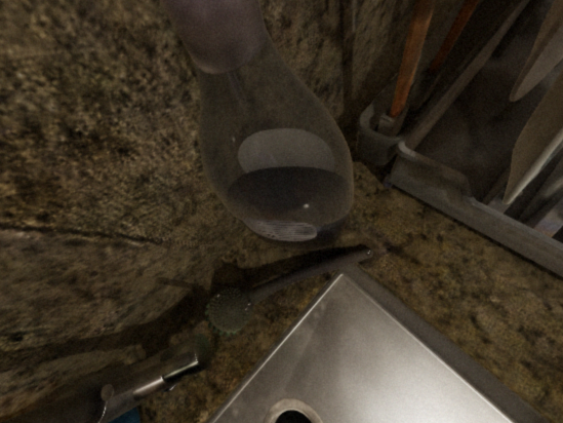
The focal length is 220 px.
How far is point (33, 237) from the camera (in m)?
0.126
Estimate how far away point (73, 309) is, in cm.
18.1
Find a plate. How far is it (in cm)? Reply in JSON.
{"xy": [550, 43], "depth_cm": 21.6}
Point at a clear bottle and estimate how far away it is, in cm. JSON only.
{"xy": [258, 144], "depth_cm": 10.2}
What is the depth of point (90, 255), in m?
0.161
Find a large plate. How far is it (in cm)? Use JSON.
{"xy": [529, 158], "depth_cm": 12.9}
